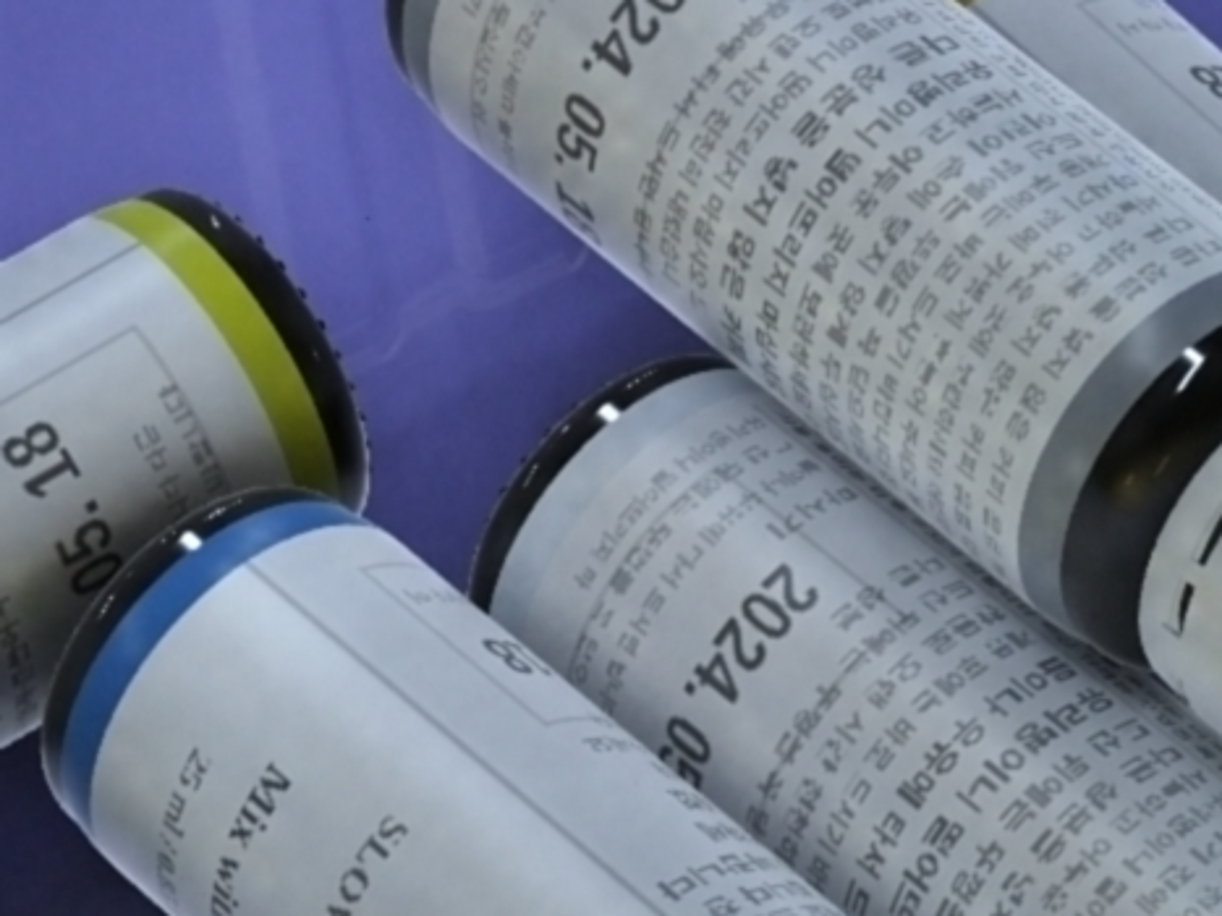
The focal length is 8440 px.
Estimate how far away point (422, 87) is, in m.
0.483
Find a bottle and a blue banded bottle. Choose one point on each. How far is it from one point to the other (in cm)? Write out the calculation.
Bottle: pixel (977, 380), depth ≈ 45.3 cm
Blue banded bottle: pixel (375, 707), depth ≈ 45.1 cm
Gap across the image ≈ 3.7 cm
Depth gap = 45.3 - 45.1 = 0.2 cm
Total distance = sqrt(gap across the image^2 + depth gap^2) = sqrt(3.7^2 + 0.2^2) = 3.7 cm
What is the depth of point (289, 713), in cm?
45.2
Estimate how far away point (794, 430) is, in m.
0.467
